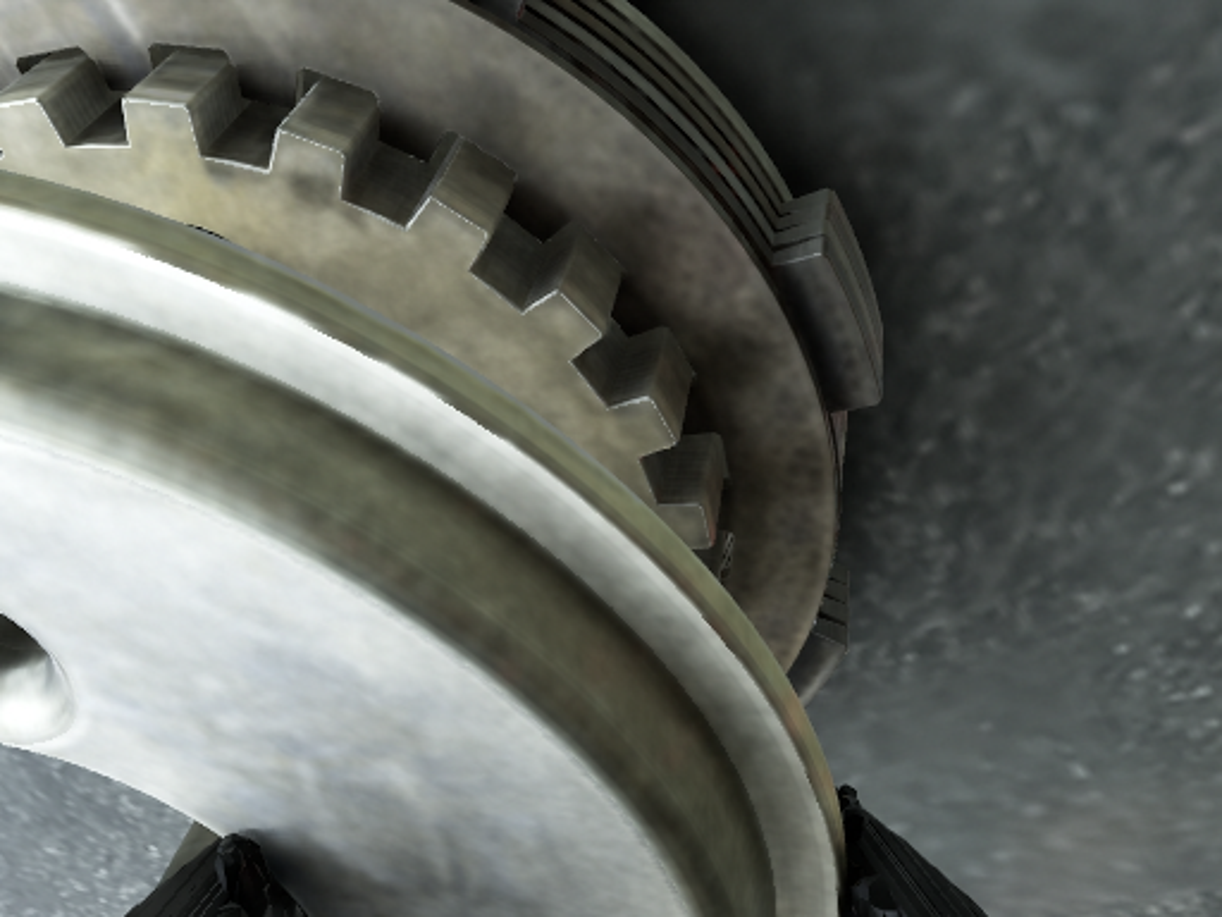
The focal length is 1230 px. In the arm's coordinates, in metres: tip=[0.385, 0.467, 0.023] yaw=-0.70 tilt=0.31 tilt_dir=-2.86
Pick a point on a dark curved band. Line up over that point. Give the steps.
Dark curved band: pixel (714, 163)
Where the gripper would land: (613, 637)
Gap right in the image ≈ 0.004 m
Gap up in the image ≈ 0.043 m
Image right, in the arm's axes = (cos(yaw), sin(yaw)) = (cos(-0.70), sin(-0.70)) = (0.765, -0.644)
Image up, in the arm's axes = (-sin(yaw), cos(yaw)) = (0.644, 0.765)
Move = gap right * image right + gap up * image up = 0.004 * (0.765, -0.644) + 0.043 * (0.644, 0.765) = (0.031, 0.030) m
Goal = tip + move = (0.385, 0.467) + (0.031, 0.030) = (0.416, 0.497) m
Distance to move = sqrt(0.031^2 + 0.030^2) = 0.043 m
Lined up before moving (within 0.02 m)? 0.043 >= 0.02, so no
